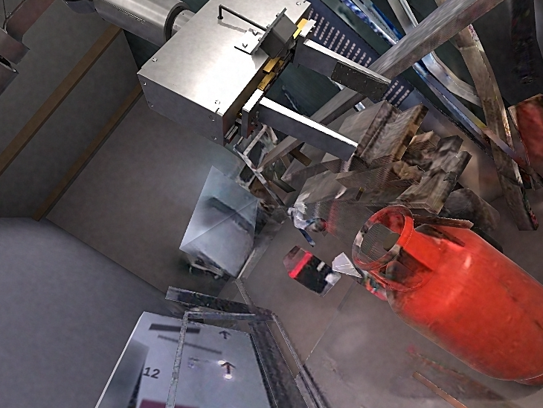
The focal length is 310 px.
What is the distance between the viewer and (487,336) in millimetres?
776

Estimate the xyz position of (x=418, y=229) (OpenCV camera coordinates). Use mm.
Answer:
(396, 69, 868)

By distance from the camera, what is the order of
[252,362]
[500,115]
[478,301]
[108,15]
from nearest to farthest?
[108,15], [478,301], [500,115], [252,362]

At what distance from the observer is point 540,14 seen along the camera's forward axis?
2.805 feet

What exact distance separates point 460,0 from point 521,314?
704 mm

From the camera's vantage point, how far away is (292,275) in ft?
6.44

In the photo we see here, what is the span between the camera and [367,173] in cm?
97.7

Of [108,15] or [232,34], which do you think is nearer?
[232,34]

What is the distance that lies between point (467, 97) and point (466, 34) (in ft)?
0.68

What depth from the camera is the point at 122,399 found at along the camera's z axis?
133.7cm

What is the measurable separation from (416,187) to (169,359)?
157.5 cm

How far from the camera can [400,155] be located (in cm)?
80.4

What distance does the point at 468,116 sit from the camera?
1056mm

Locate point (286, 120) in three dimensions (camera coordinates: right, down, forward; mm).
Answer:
(13, -71, 267)

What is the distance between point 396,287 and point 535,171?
0.58 m

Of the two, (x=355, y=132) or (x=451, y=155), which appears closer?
(x=451, y=155)

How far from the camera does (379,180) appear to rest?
0.97 meters
